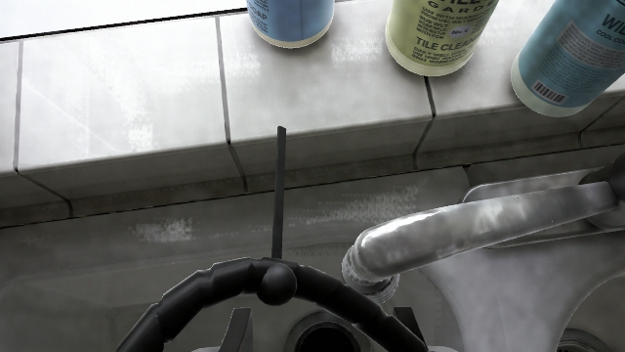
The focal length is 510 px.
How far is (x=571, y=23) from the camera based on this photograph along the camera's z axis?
0.969ft

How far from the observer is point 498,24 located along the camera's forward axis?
402mm

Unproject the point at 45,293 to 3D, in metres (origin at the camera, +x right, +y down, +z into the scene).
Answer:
(-0.257, 0.113, 0.494)

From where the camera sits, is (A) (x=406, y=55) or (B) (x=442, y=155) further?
(B) (x=442, y=155)

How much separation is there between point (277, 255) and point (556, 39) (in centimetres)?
26.6

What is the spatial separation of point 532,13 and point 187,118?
0.922 ft

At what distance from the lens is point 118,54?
39.6cm

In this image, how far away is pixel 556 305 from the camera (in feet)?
1.396

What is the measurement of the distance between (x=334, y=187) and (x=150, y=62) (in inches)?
7.23

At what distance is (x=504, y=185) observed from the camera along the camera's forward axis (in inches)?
17.51

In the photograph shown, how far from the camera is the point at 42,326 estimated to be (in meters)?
0.510

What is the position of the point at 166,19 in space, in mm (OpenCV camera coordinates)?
(-123, -132, 431)

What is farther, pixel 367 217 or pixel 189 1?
pixel 367 217

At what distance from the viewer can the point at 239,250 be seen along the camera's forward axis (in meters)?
0.444

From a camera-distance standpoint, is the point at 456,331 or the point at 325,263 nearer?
the point at 456,331

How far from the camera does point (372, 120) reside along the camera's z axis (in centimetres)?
37.7

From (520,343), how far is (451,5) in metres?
0.277
